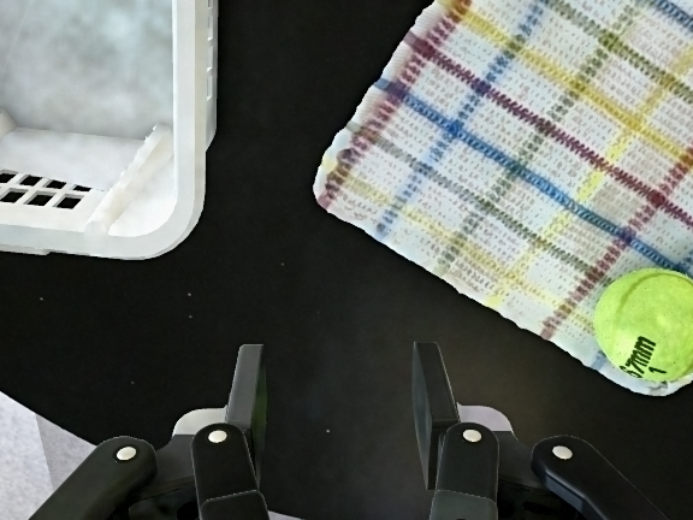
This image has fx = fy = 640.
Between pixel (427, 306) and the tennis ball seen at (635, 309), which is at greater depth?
pixel (427, 306)

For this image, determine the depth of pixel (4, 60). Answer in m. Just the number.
0.367

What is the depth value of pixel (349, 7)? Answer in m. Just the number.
0.354

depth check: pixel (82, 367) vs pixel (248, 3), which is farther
pixel (82, 367)

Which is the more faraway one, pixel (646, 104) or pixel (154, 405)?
pixel (154, 405)

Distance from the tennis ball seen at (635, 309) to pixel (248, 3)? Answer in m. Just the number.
0.275

